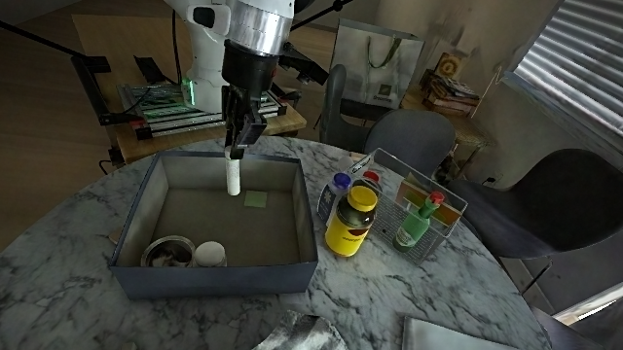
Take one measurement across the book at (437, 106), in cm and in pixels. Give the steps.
Actual size ≈ 35.8 cm
Opposite edges: (421, 102), (468, 116)
Size in pixels = √((468 − 421)² + (116 − 102)²) = 49 px
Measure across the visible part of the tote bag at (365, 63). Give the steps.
Actual size ≈ 52.8 cm
Opposite edges: (331, 56), (412, 74)
Size in pixels = √((412 − 331)² + (74 − 56)²) = 83 px
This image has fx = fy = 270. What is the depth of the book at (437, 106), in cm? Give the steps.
Distance from the camera = focal length × actual size / size in pixels = 270 × 35.8 / 49 = 197.3 cm
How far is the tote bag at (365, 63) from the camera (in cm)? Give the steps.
Distance from the camera = focal length × actual size / size in pixels = 270 × 52.8 / 83 = 171.8 cm
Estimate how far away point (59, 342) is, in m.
0.403
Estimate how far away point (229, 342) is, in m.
0.445
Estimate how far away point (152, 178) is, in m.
0.543
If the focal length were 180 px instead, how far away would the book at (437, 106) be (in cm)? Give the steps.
Distance from the camera = focal length × actual size / size in pixels = 180 × 35.8 / 49 = 131.5 cm
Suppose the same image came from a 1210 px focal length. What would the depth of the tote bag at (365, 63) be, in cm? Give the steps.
Distance from the camera = focal length × actual size / size in pixels = 1210 × 52.8 / 83 = 769.7 cm
